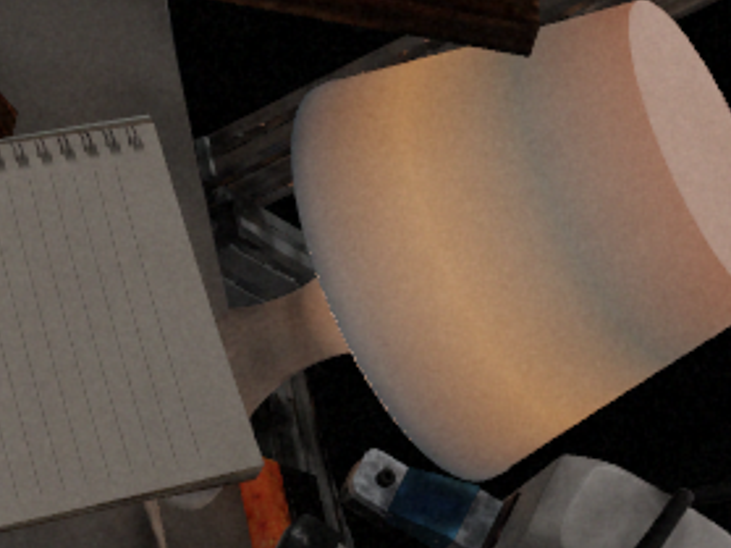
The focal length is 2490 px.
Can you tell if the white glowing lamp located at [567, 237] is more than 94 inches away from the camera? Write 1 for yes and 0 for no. 0
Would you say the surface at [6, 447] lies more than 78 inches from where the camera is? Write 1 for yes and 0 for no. 0
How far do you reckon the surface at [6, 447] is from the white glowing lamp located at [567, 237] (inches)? 11.6 inches
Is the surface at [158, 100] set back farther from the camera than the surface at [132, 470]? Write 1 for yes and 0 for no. 1
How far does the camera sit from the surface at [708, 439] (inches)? 81.4 inches
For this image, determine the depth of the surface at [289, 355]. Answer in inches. 44.5 inches
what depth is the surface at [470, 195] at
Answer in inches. 40.3 inches
